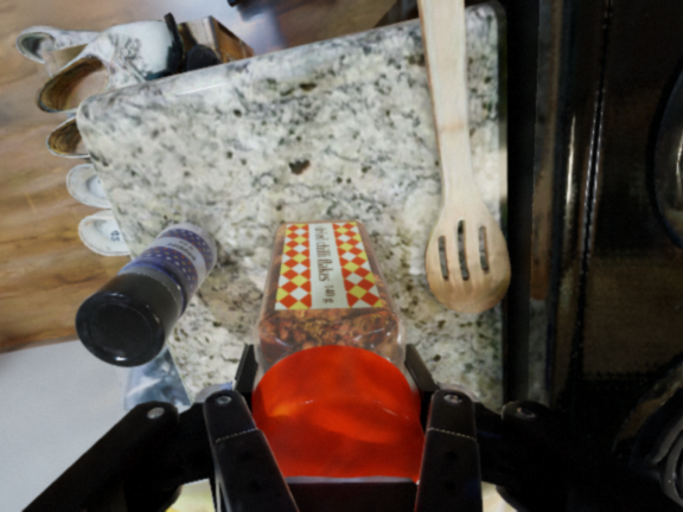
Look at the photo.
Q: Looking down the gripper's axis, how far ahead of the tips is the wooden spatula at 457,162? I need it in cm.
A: 11.3 cm
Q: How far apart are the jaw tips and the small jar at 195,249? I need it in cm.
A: 13.0 cm
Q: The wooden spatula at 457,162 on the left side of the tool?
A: no
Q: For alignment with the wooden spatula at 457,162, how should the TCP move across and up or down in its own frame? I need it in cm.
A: right: 9.2 cm / up: 8.5 cm
